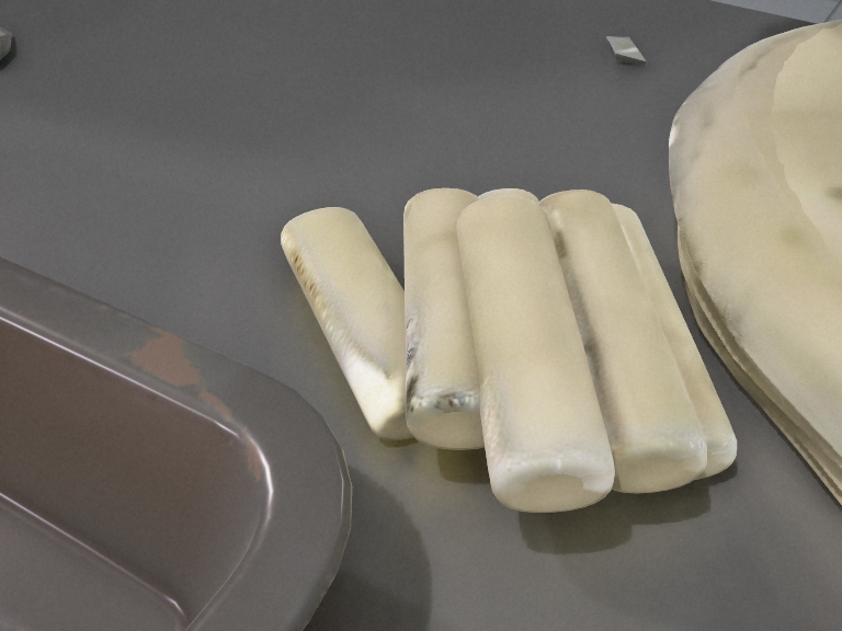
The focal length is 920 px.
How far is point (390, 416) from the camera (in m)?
0.19
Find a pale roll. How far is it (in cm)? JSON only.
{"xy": [535, 452], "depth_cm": 14.9}
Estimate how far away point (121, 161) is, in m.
0.29
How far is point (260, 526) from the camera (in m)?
0.13
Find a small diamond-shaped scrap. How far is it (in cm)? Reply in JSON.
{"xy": [622, 47], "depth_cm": 33.1}
